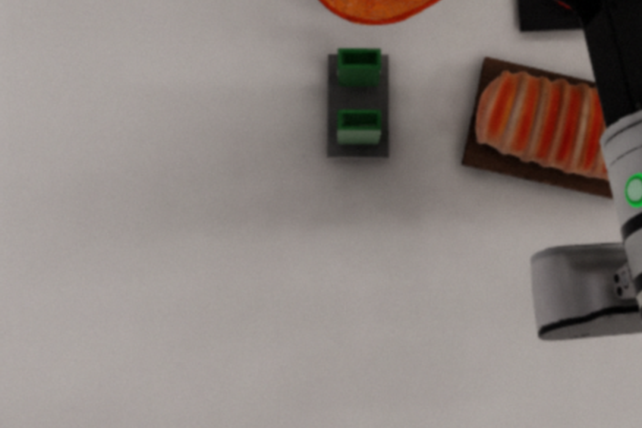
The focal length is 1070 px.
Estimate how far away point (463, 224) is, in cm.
77.4
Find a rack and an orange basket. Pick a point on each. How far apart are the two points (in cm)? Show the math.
Rack: at (352, 101), depth ≈ 77.5 cm
Orange basket: at (367, 12), depth ≈ 77.0 cm
Gap across the image ≈ 6.5 cm
Depth gap = 77.5 − 77.0 = 0.5 cm
Straight-line distance = √(gap across the image² + depth gap²) = √(6.5² + 0.5²) = 6.5 cm
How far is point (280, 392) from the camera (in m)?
0.738
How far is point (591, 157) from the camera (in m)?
0.753
